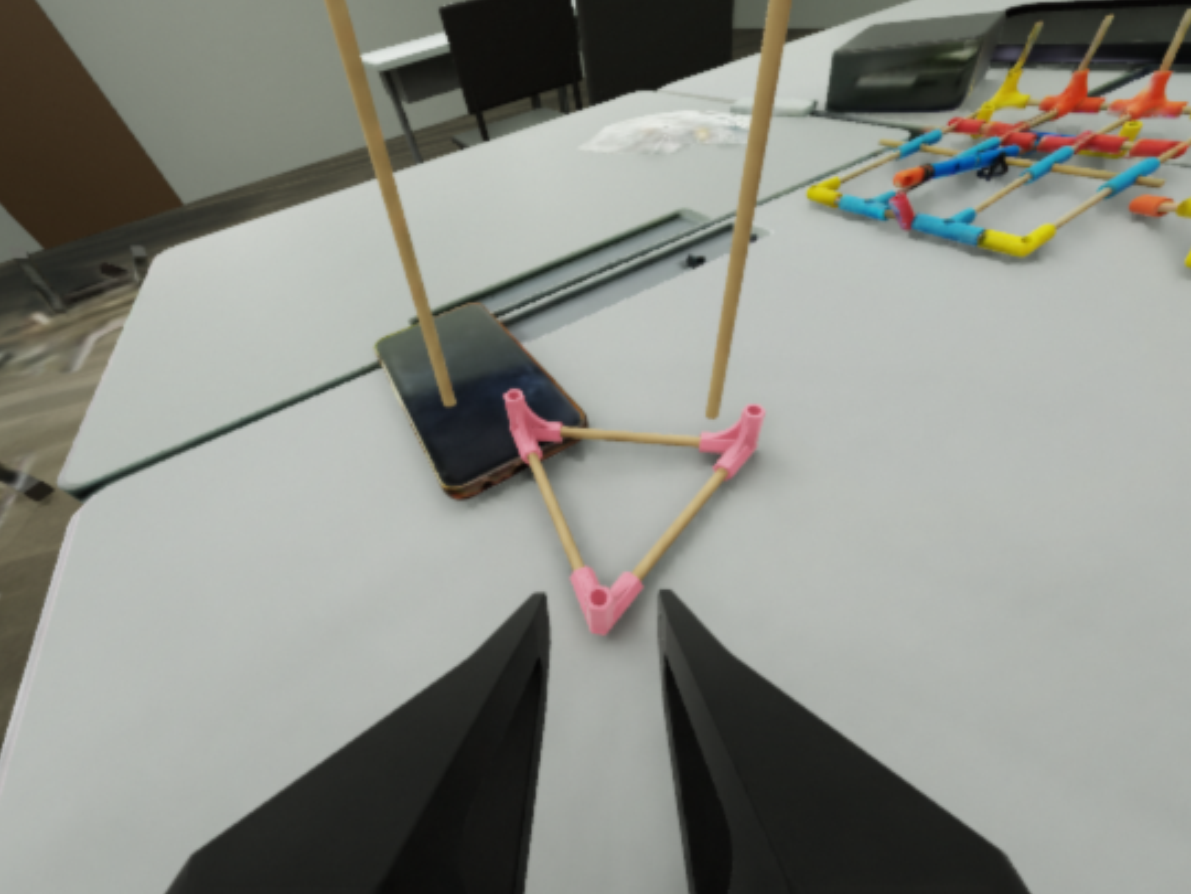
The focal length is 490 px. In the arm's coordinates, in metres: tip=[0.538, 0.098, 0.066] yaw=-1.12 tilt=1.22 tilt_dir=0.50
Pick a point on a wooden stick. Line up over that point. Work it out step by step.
Wooden stick: pixel (764, 96)
Spot straight below the gripper: (628, 692)
Error right in the picture ~ 0.050 m
Error up in the picture ~ 0.089 m
Picture right, in the arm's axes = (cos(yaw), sin(yaw)) = (cos(-1.12), sin(-1.12)) = (0.436, -0.900)
Picture up, in the arm's axes = (-sin(yaw), cos(yaw)) = (0.900, 0.436)
Move = error right * picture right + error up * picture up = 0.050 * (0.436, -0.900) + 0.089 * (0.900, 0.436) = (0.102, -0.006) m
Goal = tip + move = (0.538, 0.098) + (0.102, -0.006) = (0.640, 0.092) m
Length of the move = sqrt(0.102**2 + (-0.006)**2) = 0.102 m
Lined up to begin with (within 0.02 m)? 0.102 >= 0.02, so no
